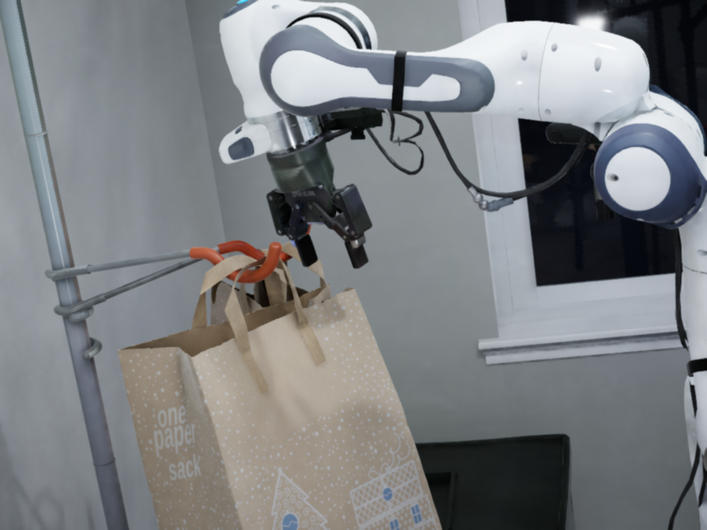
Input: Which would the camera see as farther away: point [34, 495] or point [386, 141]?
Output: point [386, 141]
Input: How far off is point [34, 495] from the pole stand at [30, 103]? A rough figure will do.
Output: approximately 0.6 m
Input: The brown paper bag at [208, 439] or point [103, 463]: which one is farther away from the camera?
Output: point [103, 463]
Input: How distant is the brown paper bag at [208, 439] from point [386, 141]? A rough figure will do.
Output: approximately 1.6 m
Input: Is point [443, 21] farther from the camera than point [208, 356], or is it the other way around?
Output: point [443, 21]
Input: What depth would a depth sensor at the camera report for the pole stand at [30, 103]? A rough figure will do.
Output: approximately 2.0 m
